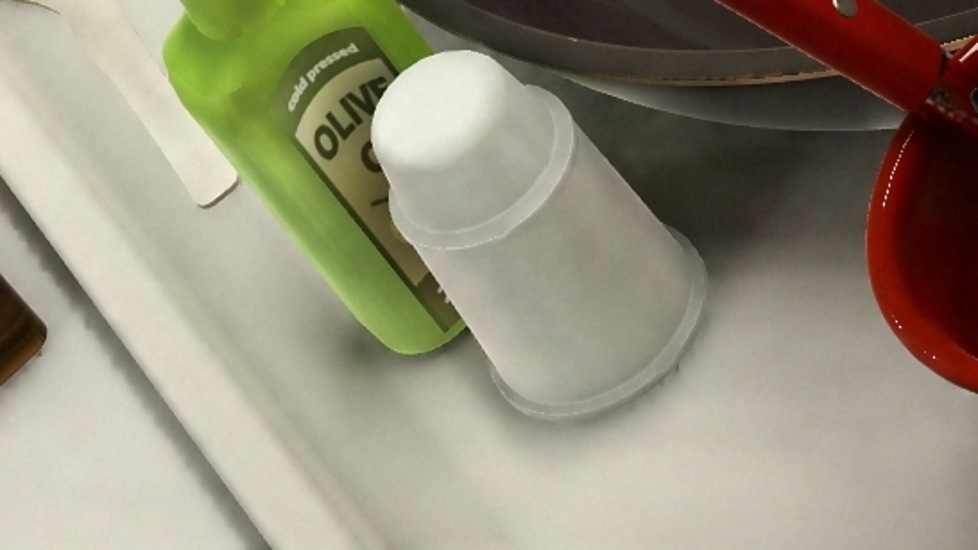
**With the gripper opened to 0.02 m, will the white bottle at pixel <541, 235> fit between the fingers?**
no

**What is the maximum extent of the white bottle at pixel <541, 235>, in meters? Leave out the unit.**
0.079

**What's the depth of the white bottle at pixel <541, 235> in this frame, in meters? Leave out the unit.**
0.941

